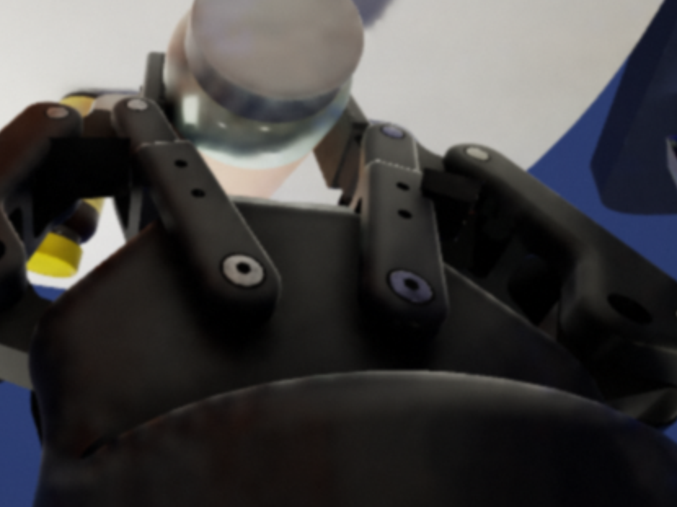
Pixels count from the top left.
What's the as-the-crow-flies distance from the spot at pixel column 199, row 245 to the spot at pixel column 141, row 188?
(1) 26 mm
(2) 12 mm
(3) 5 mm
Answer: (1) 26 mm
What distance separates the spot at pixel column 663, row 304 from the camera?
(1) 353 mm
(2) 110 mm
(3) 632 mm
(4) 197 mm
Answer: (2) 110 mm
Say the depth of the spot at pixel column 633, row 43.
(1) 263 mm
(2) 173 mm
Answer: (1) 263 mm
